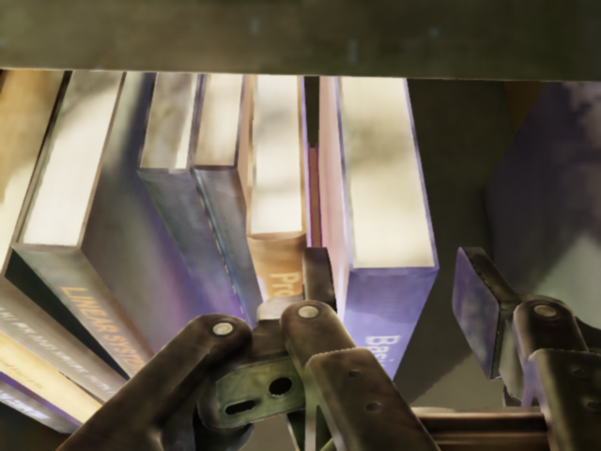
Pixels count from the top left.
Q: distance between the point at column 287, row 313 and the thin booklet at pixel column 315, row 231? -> 5.7 in
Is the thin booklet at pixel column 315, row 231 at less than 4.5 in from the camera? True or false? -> false
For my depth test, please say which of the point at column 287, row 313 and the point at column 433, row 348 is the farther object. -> the point at column 433, row 348
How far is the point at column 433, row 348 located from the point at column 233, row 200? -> 9.1 in
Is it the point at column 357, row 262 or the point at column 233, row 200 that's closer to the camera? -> the point at column 357, row 262
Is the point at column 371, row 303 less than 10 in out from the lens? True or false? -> true
